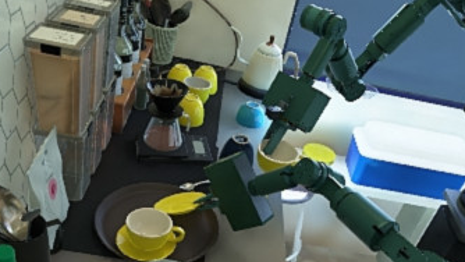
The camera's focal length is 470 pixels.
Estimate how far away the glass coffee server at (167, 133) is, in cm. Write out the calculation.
Physical size ≈ 9.4 cm
Edge pixels: (144, 133), (180, 134)
Apparent size = √((180 − 144)² + (134 − 133)²) = 36 px
Depth = focal length × physical size ÷ apparent size = 470 × 9.4 ÷ 36 = 122.7 cm
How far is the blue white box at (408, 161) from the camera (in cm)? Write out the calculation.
Physical size ≈ 27.6 cm
Edge pixels: (403, 193), (415, 128)
Apparent size = √((415 − 403)² + (193 − 128)²) = 66 px
Depth = focal length × physical size ÷ apparent size = 470 × 27.6 ÷ 66 = 196.5 cm
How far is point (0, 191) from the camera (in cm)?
82.3
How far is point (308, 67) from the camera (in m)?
1.03
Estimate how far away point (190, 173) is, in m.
1.26
